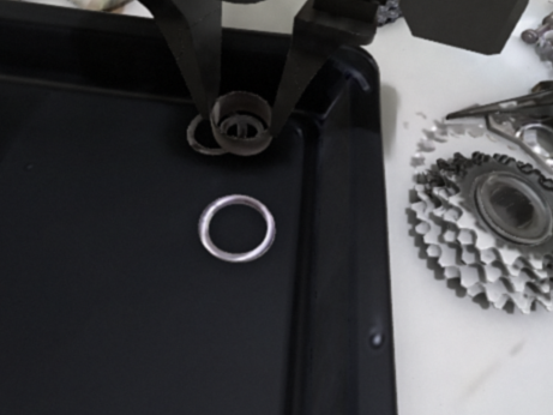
From the lens, the metal ring at pixel (251, 256) is about 0.171 m away.
Ranking the spot at pixel (461, 212) and the spot at pixel (349, 364) by depth, the farther comes out as the spot at pixel (461, 212).
From the lens, the metal bearing cup at pixel (263, 138) is about 0.180 m away.
Judging by eye, the spot at pixel (312, 70) is 0.142 m from the camera.
